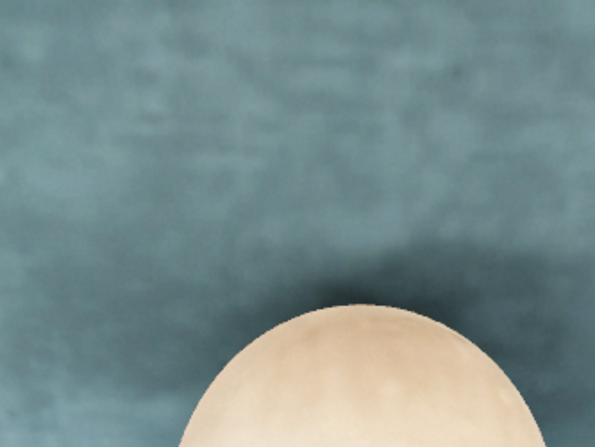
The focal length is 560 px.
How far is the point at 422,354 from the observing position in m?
0.08

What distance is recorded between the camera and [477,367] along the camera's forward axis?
84mm

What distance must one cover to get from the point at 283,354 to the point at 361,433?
0.061ft

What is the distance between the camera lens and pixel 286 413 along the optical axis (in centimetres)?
7.6

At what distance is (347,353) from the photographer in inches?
3.19

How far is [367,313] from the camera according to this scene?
0.09 m

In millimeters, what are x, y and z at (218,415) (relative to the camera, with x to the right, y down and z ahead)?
(-11, 28, 83)

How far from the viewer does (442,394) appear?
0.250 ft

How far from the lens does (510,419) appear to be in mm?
79

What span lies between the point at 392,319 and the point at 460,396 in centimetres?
1.7

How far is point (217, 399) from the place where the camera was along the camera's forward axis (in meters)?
0.09

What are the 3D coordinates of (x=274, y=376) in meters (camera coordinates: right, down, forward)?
(-0.003, 0.022, 0.082)

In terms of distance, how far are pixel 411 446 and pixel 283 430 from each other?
17 millimetres

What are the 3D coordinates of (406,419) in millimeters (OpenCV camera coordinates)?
(14, 26, 73)

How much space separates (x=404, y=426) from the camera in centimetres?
7.2

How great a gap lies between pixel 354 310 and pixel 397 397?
0.071 ft

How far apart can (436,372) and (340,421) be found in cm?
1.6
